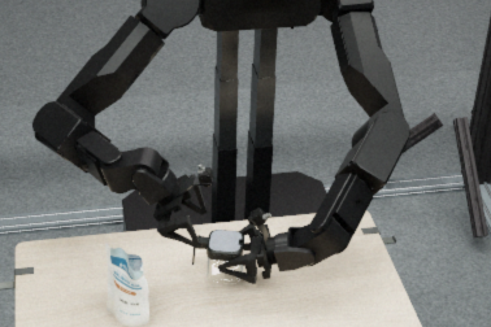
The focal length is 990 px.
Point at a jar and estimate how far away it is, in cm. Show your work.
Location: (225, 251)
Opposite edges: (215, 282), (219, 229)
Apparent size = sqrt((219 - 215)^2 + (282 - 229)^2) = 53 px
Physical size ≈ 10.9 cm
Distance = focal length * physical size / apparent size = 990 * 10.9 / 53 = 203.6 cm
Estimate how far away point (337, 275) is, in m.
2.12
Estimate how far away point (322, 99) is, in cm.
386.0
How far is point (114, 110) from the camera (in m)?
3.75
